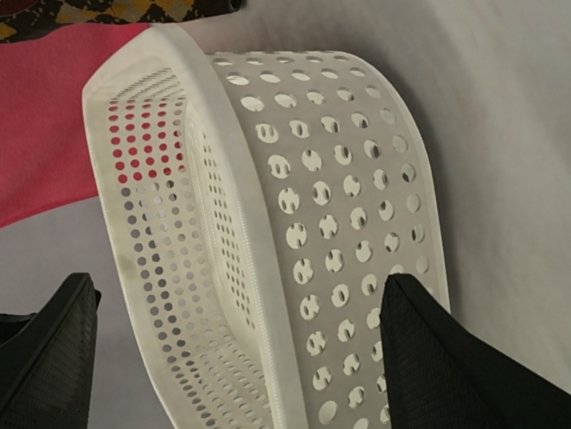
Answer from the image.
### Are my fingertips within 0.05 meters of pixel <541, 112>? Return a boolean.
false

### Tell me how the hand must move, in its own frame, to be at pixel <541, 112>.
0.086 meters right, 0.040 meters up and 0.058 meters forward

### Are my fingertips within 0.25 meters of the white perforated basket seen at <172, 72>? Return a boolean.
true

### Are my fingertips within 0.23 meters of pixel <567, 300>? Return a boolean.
true

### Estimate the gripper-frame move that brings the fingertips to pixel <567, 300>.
0.099 meters right, 0.014 meters down and 0.047 meters forward

